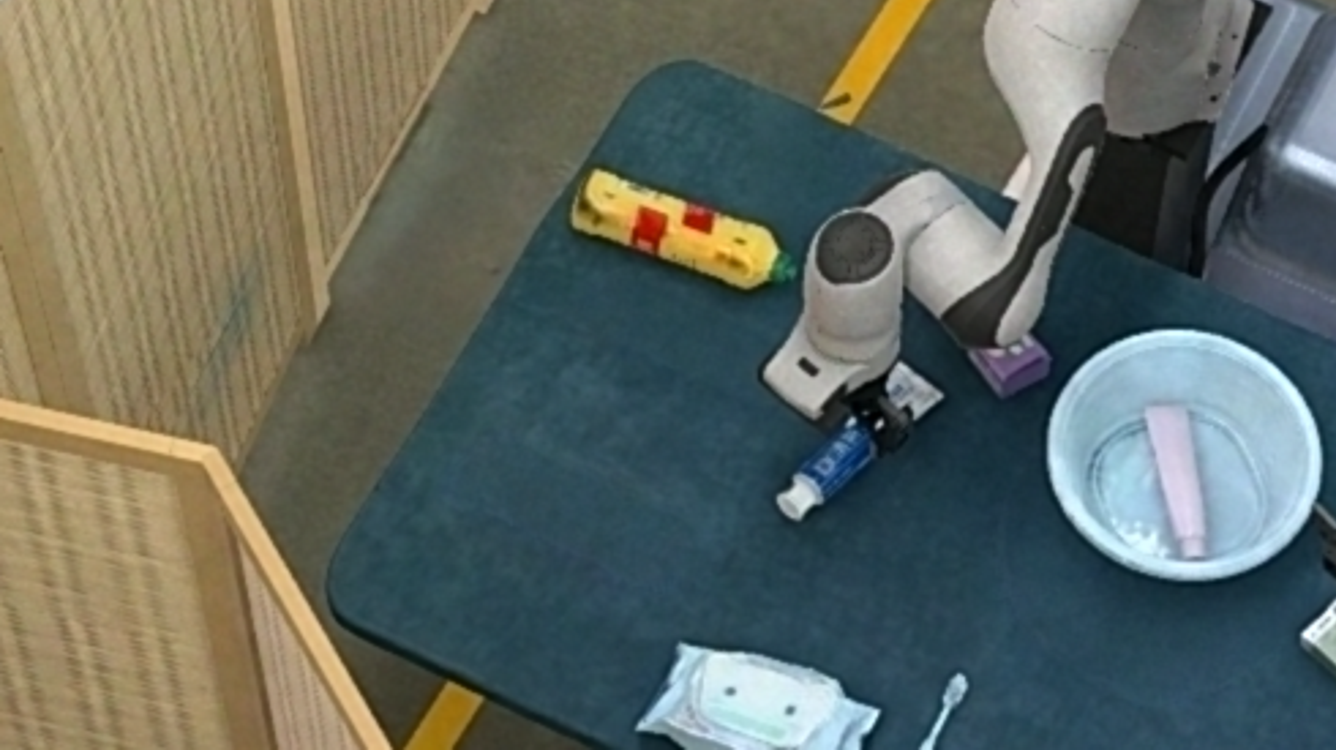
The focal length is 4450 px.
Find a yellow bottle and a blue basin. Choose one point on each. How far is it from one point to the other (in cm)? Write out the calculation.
Yellow bottle: at (631, 216), depth ≈ 433.9 cm
Blue basin: at (1250, 418), depth ≈ 427.1 cm
Gap in the image plane ≈ 62.7 cm
Depth gap = 433.9 - 427.1 = 6.8 cm
Straight-line distance = sqrt(gap in the image plane^2 + depth gap^2) = sqrt(62.7^2 + 6.8^2) = 63.1 cm
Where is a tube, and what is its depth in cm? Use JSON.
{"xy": [1179, 462], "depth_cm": 424.6}
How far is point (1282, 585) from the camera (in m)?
4.204
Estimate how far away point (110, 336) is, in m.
4.396
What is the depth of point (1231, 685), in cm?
414.4
